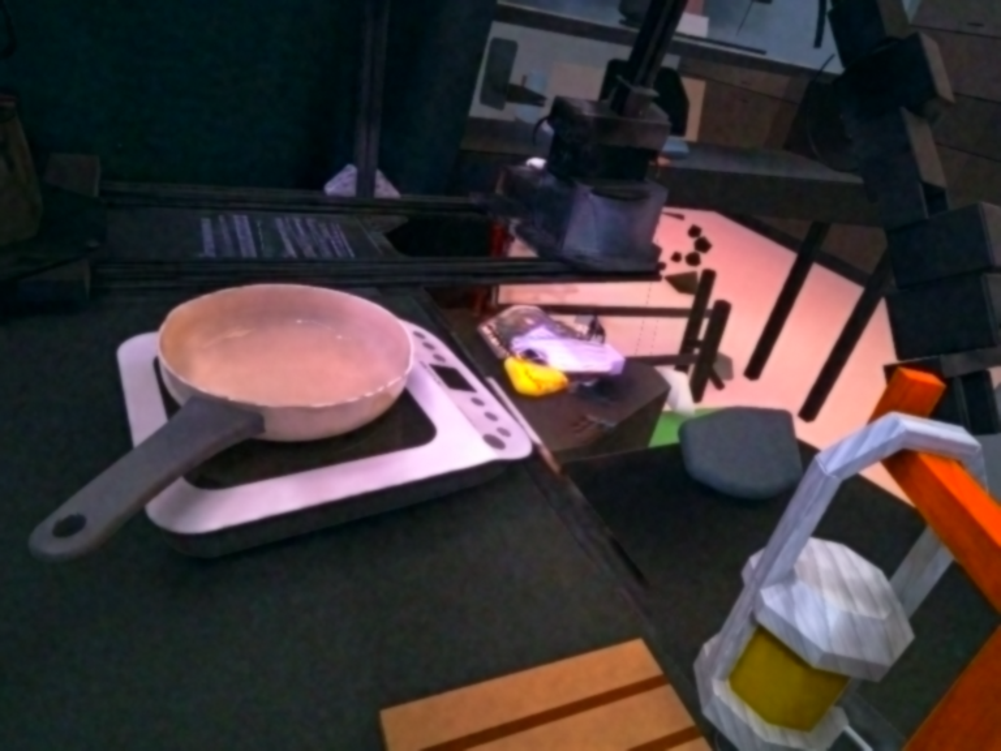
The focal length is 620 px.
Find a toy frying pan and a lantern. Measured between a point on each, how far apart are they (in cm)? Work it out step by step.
Toy frying pan: pixel (290, 333), depth ≈ 34.8 cm
Lantern: pixel (858, 621), depth ≈ 11.5 cm
Offset across the image ≈ 19.7 cm
Depth offset = 34.8 − 11.5 = 23.3 cm
Total distance = √(offset across the image² + depth offset²) = √(19.7² + 23.3²) = 30.5 cm
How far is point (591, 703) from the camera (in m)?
0.209
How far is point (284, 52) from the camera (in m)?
0.578
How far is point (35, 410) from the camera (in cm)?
31.6
